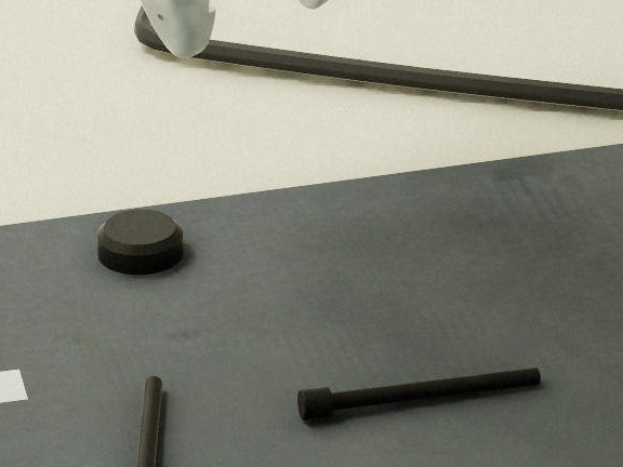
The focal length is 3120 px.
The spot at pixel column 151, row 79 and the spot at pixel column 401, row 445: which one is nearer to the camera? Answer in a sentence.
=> Of the two, the spot at pixel column 151, row 79 and the spot at pixel column 401, row 445, the one nearest the camera is the spot at pixel column 401, row 445.
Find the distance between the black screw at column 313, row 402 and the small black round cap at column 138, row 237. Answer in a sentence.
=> Measured point to point, the black screw at column 313, row 402 and the small black round cap at column 138, row 237 are 6.1 centimetres apart.
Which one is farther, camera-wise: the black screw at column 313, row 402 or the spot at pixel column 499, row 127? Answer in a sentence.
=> Of the black screw at column 313, row 402 and the spot at pixel column 499, row 127, the camera is farther from the spot at pixel column 499, row 127.
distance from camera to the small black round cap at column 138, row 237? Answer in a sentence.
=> The small black round cap at column 138, row 237 has a depth from the camera of 55.8 centimetres.
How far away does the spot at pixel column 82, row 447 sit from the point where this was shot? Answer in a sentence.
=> The spot at pixel column 82, row 447 has a depth from the camera of 50.9 centimetres.
